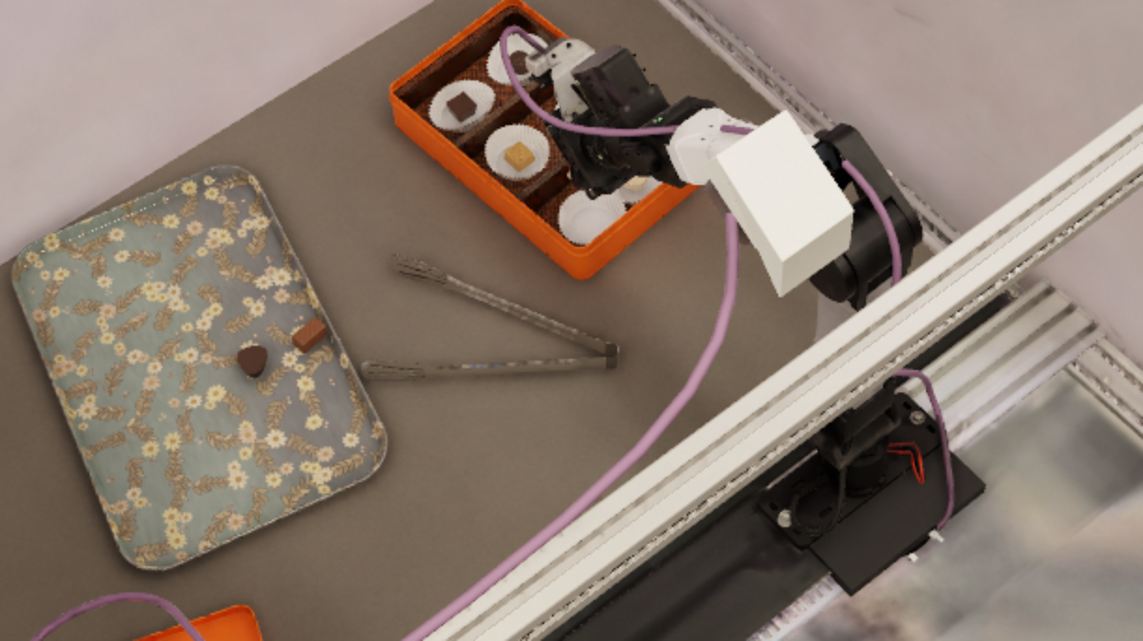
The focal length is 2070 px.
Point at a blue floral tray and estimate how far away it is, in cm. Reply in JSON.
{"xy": [221, 264], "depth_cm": 229.1}
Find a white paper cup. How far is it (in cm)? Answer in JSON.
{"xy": [496, 157], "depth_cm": 234.1}
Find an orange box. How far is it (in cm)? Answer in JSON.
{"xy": [578, 260], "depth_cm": 222.2}
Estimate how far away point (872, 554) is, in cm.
202.1
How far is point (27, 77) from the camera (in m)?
2.16
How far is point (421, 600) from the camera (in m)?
2.04
